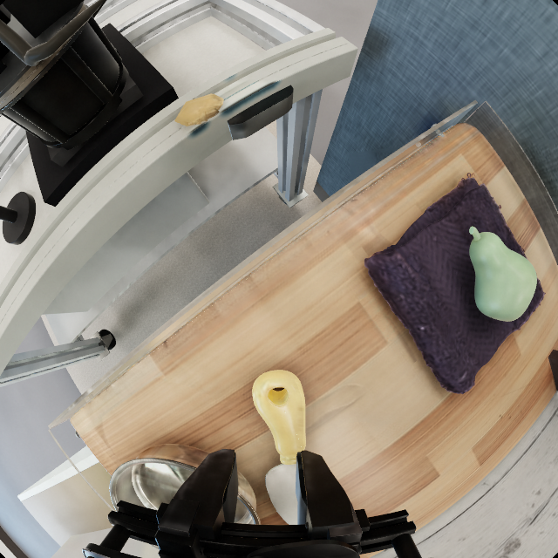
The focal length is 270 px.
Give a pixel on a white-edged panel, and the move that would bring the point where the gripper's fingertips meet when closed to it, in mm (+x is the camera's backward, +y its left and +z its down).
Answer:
[59,474], offset (-110, 293, 184)

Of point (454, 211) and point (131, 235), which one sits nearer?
point (454, 211)

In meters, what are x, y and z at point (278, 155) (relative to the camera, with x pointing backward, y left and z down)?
(-0.425, 0.001, -0.210)

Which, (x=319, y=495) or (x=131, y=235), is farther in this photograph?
(x=131, y=235)

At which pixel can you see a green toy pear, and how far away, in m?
[494, 262], 0.103 m

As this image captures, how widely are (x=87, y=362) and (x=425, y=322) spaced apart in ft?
2.867

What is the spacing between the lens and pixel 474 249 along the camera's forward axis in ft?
0.364

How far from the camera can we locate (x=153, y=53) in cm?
21.2

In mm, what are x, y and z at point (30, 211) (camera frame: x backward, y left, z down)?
(-193, 263, -72)

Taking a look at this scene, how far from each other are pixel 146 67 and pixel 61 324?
22.27 inches

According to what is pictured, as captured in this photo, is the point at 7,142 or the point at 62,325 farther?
the point at 62,325

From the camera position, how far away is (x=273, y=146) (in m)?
0.484

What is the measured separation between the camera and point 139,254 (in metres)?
0.447

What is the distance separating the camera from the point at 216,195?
478 millimetres

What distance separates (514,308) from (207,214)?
1.554 ft

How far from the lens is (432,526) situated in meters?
0.125

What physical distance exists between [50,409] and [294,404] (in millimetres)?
1062

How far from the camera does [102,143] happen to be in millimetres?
159

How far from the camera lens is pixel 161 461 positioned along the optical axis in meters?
0.109

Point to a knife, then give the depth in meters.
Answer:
(284,420), 0.121 meters
